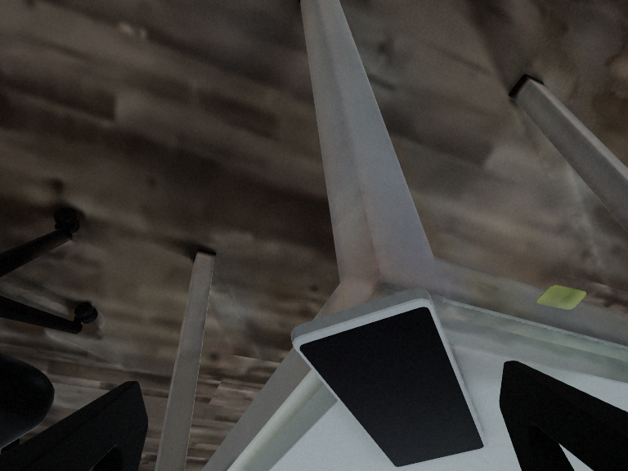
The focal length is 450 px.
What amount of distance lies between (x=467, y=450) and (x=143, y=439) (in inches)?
12.53

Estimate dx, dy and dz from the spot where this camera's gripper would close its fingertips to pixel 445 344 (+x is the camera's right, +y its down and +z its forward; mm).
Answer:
(72, 22, 140)

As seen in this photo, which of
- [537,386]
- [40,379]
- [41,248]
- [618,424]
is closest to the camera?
[618,424]

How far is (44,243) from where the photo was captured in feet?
3.47

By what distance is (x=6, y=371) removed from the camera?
847 mm

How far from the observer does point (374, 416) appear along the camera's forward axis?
0.31 meters

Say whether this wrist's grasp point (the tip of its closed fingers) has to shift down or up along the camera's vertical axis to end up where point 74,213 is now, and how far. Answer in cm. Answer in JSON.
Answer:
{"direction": "up", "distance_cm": 9.4}

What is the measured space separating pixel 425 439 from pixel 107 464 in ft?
0.95

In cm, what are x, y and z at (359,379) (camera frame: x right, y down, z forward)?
(2.7, 8.7, 27.1)

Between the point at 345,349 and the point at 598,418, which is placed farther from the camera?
the point at 345,349

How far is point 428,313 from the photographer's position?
0.23 m

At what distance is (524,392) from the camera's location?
3.87 inches

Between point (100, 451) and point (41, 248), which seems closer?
point (100, 451)

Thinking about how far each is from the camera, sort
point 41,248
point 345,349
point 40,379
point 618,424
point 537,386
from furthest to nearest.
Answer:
point 41,248, point 40,379, point 345,349, point 537,386, point 618,424

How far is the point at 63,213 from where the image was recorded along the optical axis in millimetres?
1094

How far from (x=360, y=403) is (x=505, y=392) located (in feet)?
0.65

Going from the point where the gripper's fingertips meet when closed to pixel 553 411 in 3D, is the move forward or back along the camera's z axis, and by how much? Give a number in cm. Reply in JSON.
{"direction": "back", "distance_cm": 2.5}

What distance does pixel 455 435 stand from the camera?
335mm

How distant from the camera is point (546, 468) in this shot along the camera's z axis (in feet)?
0.31

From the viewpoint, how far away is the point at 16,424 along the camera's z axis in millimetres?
886

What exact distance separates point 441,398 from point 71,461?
257mm

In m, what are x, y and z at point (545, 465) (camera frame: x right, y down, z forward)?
(0.048, 0.048, 0.094)

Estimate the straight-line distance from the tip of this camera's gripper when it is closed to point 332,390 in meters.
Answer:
0.18

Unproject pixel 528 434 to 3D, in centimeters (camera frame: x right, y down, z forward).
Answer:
(4.7, 4.3, 9.8)

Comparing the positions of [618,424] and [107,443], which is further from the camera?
[107,443]

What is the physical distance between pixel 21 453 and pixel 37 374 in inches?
39.04

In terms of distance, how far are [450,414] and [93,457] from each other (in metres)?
0.27
